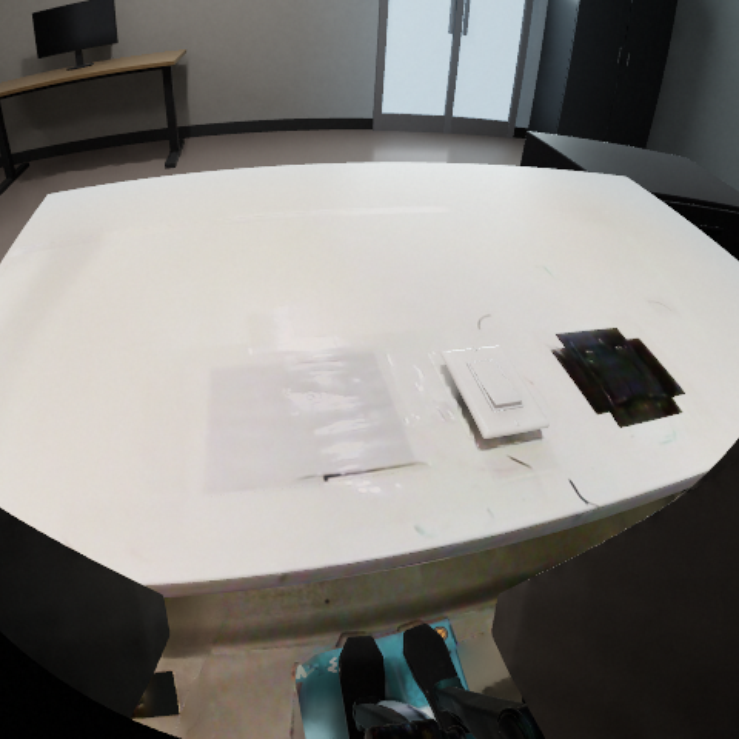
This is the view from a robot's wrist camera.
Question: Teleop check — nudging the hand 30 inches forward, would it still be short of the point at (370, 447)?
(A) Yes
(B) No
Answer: B

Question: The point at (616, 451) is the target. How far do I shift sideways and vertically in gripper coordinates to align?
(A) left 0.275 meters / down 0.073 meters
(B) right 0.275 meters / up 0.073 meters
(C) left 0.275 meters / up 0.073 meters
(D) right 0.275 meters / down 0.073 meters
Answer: D

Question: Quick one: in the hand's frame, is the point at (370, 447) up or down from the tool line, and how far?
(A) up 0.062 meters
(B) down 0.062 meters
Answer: B

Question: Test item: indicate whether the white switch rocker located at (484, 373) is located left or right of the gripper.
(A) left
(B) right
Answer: B

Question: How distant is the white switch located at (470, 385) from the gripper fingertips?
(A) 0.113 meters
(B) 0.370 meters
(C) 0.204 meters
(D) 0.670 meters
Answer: B

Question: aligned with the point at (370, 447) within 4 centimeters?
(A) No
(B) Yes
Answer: A

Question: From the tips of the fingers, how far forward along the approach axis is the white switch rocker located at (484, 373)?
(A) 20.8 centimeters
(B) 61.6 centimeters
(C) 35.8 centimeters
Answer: C

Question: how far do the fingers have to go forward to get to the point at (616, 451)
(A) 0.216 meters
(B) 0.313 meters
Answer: B

